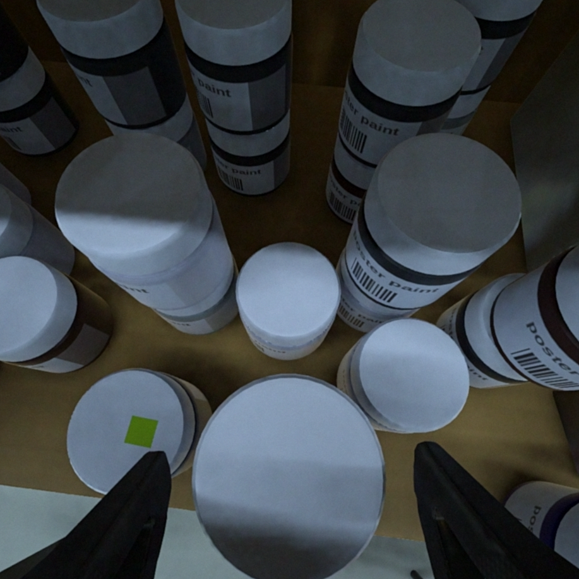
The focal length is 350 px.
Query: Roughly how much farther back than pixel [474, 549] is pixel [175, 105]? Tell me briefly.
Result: That's about 0.113 m.
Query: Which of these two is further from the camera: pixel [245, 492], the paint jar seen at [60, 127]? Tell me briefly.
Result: Farther: the paint jar seen at [60, 127]
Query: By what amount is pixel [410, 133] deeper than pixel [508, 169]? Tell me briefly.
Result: Looks like 0.038 m.
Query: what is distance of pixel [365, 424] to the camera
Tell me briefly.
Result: It's roughly 0.085 m from the lens.
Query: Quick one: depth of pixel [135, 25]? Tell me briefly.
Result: It's 0.141 m away.
